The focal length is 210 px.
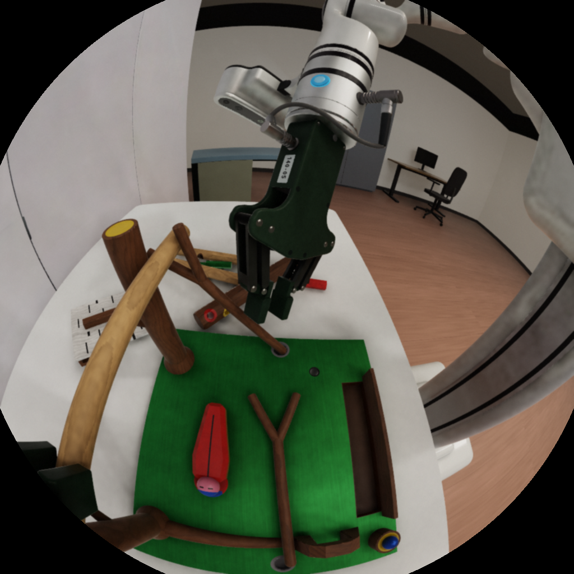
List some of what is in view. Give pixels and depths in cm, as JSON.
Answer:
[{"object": "log", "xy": [218, 310], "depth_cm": 24.4}, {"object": "ridge pole", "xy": [120, 323], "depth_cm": 7.4}, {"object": "forked stick", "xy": [255, 402], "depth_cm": 17.0}]

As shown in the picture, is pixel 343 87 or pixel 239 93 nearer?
pixel 343 87

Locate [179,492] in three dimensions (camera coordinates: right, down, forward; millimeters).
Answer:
(-88, 168, 101)

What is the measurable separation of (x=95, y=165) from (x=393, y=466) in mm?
715

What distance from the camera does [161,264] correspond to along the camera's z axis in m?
0.11

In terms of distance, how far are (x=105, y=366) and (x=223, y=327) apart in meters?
0.19

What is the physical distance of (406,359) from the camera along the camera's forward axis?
0.24 metres

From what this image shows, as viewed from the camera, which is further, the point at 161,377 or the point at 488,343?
the point at 488,343

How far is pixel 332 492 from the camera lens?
0.387 ft

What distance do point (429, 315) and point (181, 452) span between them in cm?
168.0

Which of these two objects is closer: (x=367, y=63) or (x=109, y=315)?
(x=367, y=63)

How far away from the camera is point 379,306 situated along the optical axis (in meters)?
0.31

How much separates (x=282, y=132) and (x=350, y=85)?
0.07 meters

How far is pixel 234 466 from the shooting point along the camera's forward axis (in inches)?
5.11

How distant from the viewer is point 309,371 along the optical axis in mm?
207

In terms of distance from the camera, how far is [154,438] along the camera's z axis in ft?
0.43

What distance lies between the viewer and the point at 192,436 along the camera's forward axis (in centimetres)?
14.3

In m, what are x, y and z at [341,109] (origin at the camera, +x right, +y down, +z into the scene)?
(0.035, -0.116, 0.103)
